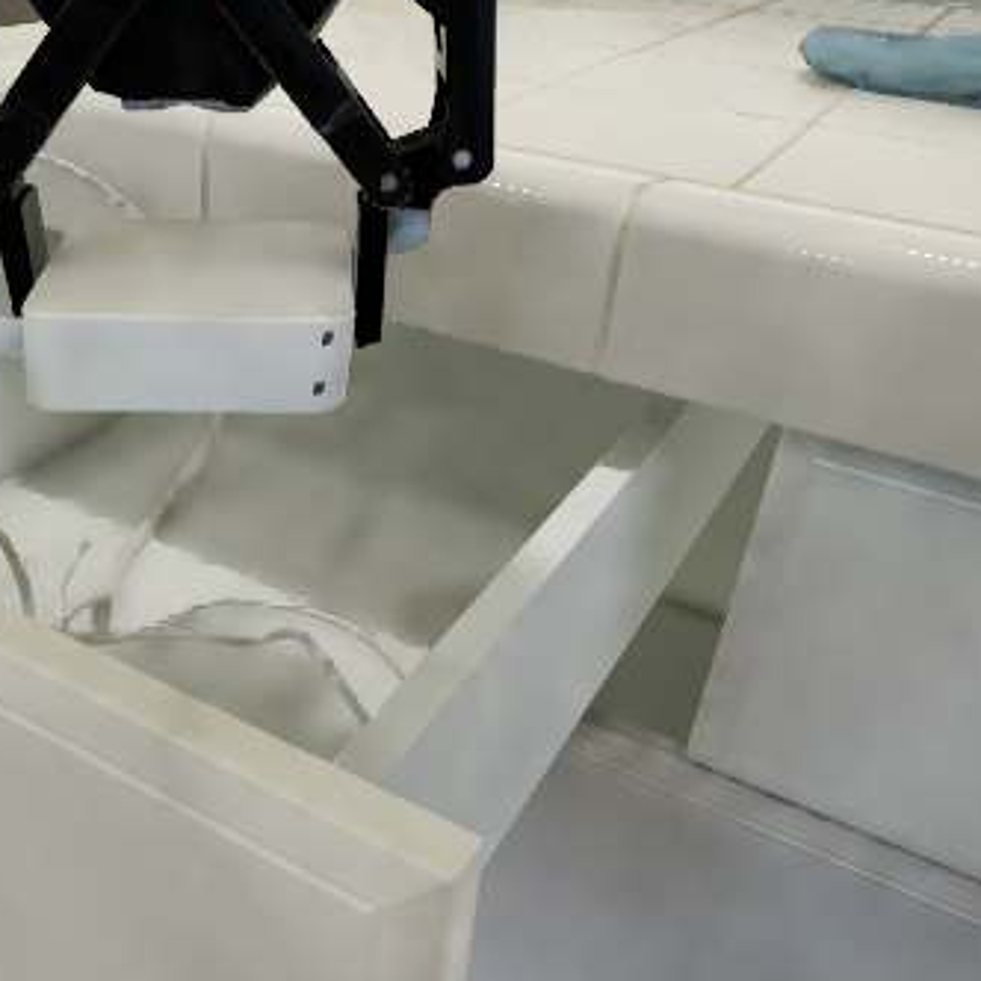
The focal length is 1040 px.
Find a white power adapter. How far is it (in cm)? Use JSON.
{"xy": [279, 291], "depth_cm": 26.2}
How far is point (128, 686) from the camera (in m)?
0.205
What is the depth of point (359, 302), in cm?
27.7
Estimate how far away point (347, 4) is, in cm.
63.5
